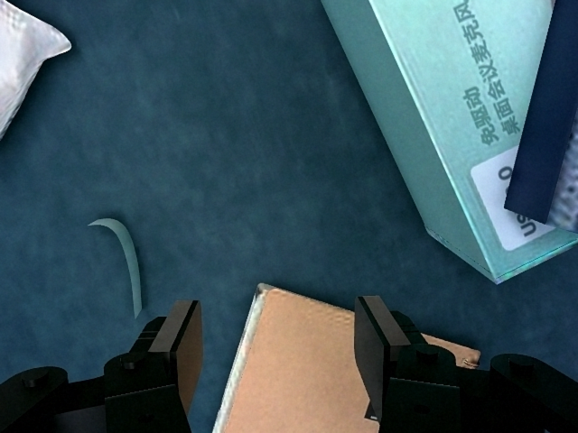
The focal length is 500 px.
Prompt: Along the viewing direction, how far away is the surface at column 545, row 86? [centimeters]
Response: 20.0

Prompt: Along the viewing direction, how far away is the surface at column 237, row 426? [centimeters]
Response: 33.9

Prompt: Along the viewing direction, how far away is the thin curved strip seen at column 121, row 228? [centimeters]
Response: 31.3

Prompt: Along the viewing direction, how far away is the surface at column 570, row 63? [centimeters]
Response: 18.6

Prompt: Along the viewing direction, how far away is the surface at column 172, row 388? [centimeters]
Response: 8.9

Prompt: Along the viewing direction, how far away is the surface at column 451, row 56? [centimeters]
Response: 20.7

Prompt: What's the depth of the surface at column 563, row 7 in this frame? [centimeters]
Response: 19.7

